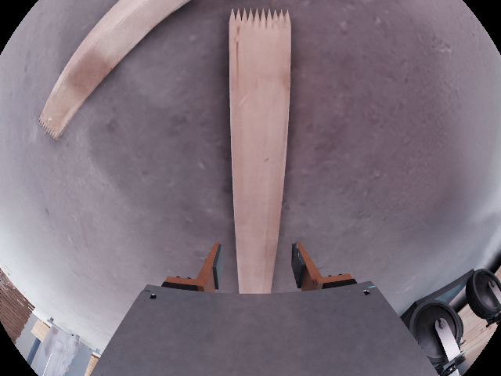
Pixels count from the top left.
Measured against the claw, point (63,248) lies left.
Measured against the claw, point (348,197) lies right.
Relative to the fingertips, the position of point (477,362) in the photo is lower.
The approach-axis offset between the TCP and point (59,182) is 1 centimetre.
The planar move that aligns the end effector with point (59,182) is 26 centimetres left and 7 centimetres up.
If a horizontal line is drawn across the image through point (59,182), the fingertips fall below it.
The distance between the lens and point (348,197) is 17 centimetres.
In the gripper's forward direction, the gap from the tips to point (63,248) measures 5 centimetres.
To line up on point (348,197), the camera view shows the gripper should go up.
